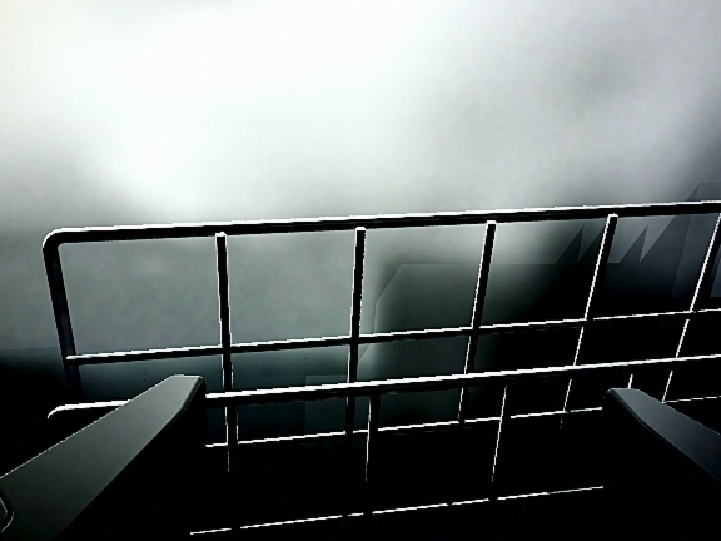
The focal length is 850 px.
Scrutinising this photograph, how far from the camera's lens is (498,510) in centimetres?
31.6

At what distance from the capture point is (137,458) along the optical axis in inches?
3.25

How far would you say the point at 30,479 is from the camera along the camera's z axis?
7.7cm

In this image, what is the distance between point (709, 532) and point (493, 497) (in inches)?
4.30

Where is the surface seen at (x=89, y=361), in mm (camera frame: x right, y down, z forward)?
(-57, 19, 182)

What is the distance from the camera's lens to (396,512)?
0.23 meters

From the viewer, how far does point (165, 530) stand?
92 millimetres

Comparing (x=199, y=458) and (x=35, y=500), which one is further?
(x=199, y=458)

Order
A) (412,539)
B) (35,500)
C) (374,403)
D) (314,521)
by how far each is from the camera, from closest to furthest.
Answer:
(35,500)
(374,403)
(314,521)
(412,539)

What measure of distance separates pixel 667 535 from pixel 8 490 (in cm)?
6.6

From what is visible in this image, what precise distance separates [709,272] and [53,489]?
16.8 centimetres

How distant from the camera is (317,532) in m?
0.30

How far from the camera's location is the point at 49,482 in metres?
0.08

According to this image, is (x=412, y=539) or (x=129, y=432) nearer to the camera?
(x=129, y=432)

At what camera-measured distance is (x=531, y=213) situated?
18.4 centimetres

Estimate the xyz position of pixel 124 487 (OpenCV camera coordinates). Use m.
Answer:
(-0.022, 0.020, 0.079)
